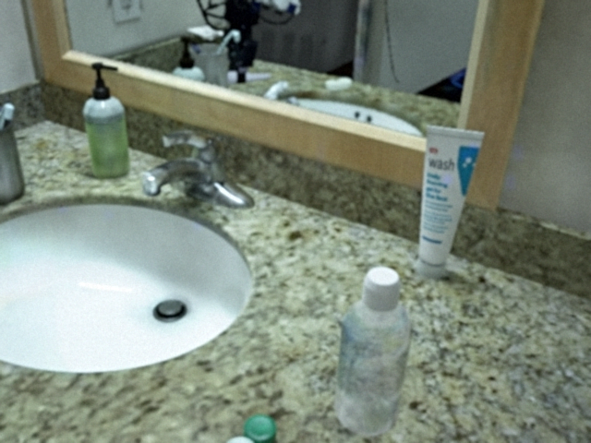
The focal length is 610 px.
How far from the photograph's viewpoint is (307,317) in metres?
0.704

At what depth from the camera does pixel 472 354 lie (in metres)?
0.659

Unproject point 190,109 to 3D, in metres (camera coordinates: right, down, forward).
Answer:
(-0.165, -0.177, 0.968)

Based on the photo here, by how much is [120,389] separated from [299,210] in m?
0.403

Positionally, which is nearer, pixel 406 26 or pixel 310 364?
pixel 310 364

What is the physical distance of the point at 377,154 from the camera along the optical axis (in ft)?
2.692

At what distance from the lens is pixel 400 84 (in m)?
0.776

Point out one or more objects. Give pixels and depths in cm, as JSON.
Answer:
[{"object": "clear bottle", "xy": [369, 370], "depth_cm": 51.6}, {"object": "metal faucet", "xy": [191, 173], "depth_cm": 87.6}, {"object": "green soap bottle", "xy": [115, 164], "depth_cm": 97.0}]

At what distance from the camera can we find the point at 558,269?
0.753m

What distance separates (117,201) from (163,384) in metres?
0.417

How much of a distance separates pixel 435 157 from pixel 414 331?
0.201 m

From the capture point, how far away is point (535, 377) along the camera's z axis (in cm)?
63.4

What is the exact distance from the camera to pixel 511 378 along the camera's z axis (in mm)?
630

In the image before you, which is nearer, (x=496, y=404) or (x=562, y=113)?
(x=496, y=404)

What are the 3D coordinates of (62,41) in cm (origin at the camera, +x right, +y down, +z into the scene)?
(-40.5, -31.4, 106.9)

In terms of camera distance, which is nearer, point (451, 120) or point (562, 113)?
point (562, 113)

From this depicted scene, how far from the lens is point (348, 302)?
0.731 m

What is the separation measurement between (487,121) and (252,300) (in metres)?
0.347
